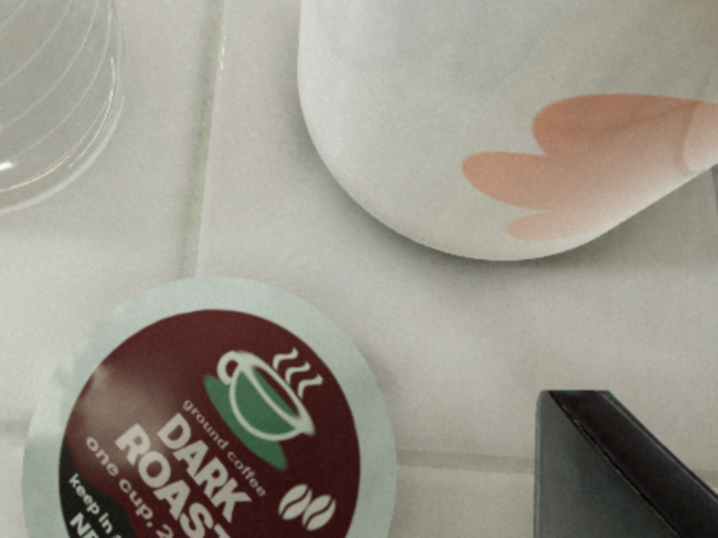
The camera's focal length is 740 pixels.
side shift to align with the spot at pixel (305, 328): Right by 1.1 centimetres.
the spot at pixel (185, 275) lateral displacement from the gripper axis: Left by 1.2 centimetres.
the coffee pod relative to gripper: Right by 0.0 centimetres / down by 1.0 centimetres / forward by 0.7 centimetres.
